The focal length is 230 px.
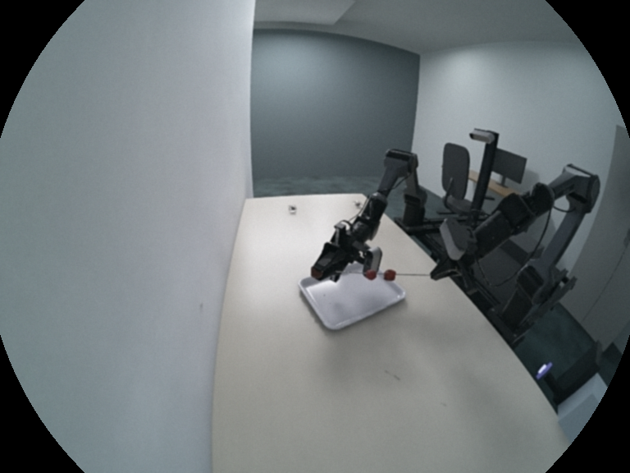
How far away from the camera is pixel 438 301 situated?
0.560 metres

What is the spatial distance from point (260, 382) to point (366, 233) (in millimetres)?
430

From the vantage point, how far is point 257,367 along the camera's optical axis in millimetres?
391

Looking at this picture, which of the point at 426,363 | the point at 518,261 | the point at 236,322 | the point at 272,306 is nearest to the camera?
the point at 426,363

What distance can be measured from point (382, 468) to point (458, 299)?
1.657 feet

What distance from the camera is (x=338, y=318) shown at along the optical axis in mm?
514

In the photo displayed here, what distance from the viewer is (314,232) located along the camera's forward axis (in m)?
0.877

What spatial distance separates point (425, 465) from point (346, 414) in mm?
180

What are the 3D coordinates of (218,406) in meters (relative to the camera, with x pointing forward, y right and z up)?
(0.304, -0.174, -0.308)

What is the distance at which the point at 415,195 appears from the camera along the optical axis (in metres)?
0.840

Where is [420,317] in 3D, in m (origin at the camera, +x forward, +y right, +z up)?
(0.515, 0.270, -0.207)

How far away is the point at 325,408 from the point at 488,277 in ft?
2.399

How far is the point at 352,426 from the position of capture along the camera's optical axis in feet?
0.955

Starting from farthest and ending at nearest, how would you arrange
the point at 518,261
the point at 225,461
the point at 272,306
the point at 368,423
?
1. the point at 518,261
2. the point at 272,306
3. the point at 368,423
4. the point at 225,461

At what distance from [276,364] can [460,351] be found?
41.9 centimetres

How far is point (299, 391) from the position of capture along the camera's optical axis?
35.3cm

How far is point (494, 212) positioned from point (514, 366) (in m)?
0.396

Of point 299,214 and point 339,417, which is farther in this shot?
point 299,214

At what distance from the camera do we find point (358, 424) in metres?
0.295

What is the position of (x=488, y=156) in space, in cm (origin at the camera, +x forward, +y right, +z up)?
(52.9, 53.7, 24.7)

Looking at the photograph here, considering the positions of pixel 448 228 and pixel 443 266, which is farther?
pixel 443 266

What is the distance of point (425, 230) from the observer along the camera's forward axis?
36.61 inches

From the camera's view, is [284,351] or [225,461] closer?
[225,461]
